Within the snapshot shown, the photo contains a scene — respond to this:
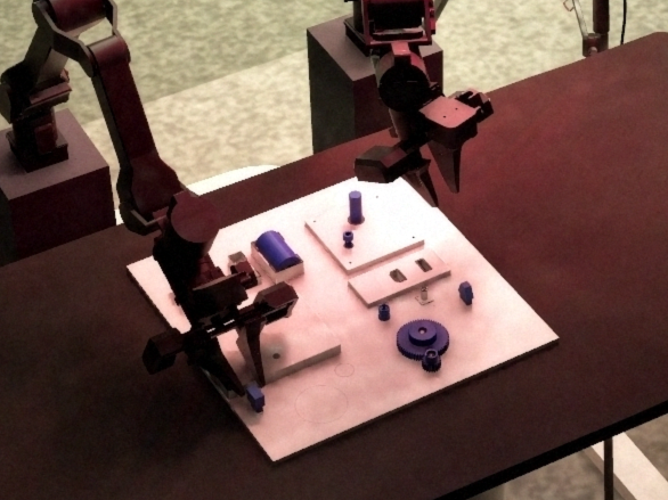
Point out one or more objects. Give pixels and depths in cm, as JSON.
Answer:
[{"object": "large blue gear", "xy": [406, 343], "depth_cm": 263.8}, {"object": "large blue cylinder", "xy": [283, 255], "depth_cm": 272.6}, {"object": "light stand", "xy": [600, 17], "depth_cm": 308.6}]

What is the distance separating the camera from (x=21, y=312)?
8.937 ft

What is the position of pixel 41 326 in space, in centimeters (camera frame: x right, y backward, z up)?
(-35.2, -270.5, -9.2)

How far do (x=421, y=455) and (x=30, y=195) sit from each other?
68.4 centimetres

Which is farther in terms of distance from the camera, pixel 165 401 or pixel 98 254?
pixel 98 254

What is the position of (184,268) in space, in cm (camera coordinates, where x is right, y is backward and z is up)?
(-17.2, -258.3, -2.1)

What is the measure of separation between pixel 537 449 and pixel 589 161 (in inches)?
20.30

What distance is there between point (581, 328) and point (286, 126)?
1666mm

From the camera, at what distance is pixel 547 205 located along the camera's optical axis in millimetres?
2839

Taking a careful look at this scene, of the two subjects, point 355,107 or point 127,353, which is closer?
point 127,353

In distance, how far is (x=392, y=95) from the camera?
252.8cm

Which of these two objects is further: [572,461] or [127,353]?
[572,461]

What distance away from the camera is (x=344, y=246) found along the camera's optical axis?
2.77m

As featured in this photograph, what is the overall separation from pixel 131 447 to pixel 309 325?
0.27 metres

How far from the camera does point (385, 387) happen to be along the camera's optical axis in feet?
8.53

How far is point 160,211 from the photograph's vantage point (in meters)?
2.58

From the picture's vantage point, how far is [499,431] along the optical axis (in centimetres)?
255.0

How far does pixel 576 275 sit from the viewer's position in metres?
2.74
